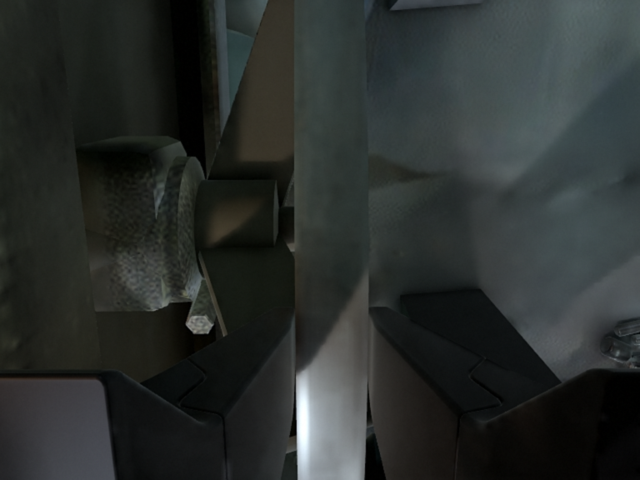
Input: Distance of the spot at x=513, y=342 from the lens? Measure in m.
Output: 0.723 metres
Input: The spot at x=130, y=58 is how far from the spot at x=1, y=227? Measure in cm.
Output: 15.3 centimetres
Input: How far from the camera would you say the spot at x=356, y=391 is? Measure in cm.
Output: 10.2 centimetres
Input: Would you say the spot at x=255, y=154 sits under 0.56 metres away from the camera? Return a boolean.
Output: True
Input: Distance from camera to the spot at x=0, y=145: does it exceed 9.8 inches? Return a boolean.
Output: False
